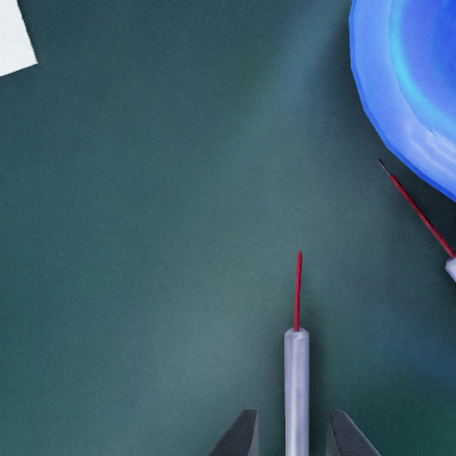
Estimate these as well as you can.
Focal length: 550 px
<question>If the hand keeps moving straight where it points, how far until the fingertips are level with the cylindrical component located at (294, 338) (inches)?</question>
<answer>Around 0.9 in to go.</answer>
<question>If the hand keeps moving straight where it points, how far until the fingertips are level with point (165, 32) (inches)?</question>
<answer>Around 1.9 in to go.</answer>
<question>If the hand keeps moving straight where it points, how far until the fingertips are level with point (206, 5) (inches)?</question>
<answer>Around 1.8 in to go.</answer>
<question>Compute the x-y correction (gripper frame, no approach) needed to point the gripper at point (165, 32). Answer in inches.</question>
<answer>It's 1.1 in left and 2.9 in up.</answer>
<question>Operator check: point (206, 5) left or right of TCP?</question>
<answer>Left, I think.</answer>
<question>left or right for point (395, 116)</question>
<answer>I'd say right.</answer>
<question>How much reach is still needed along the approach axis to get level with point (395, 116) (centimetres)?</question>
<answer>Approx. 0.6 cm.</answer>
